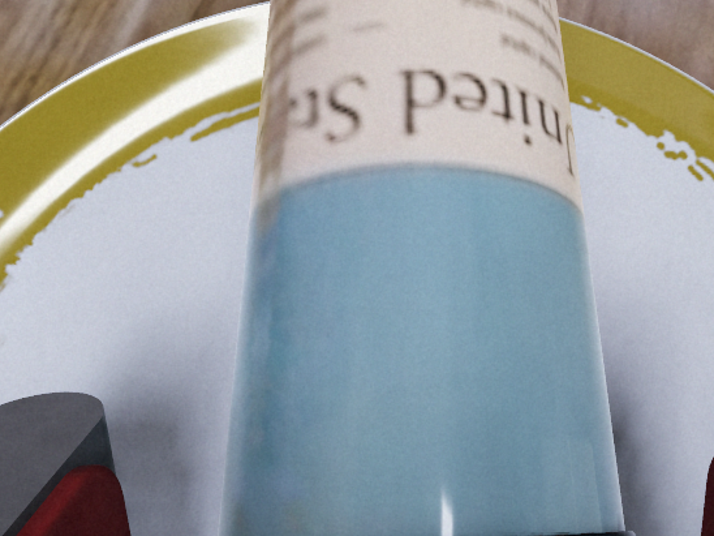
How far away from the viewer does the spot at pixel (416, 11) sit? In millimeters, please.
98 millimeters from the camera.
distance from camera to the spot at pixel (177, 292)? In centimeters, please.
The spot at pixel (177, 292) sits about 16.3 centimeters away.
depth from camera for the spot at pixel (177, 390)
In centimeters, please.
Looks like 15.4 centimeters.
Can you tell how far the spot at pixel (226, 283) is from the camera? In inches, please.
6.4 inches or so.
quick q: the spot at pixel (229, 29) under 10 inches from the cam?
Yes
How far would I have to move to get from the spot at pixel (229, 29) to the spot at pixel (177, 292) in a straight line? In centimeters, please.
About 7.5 centimeters, straight-line.
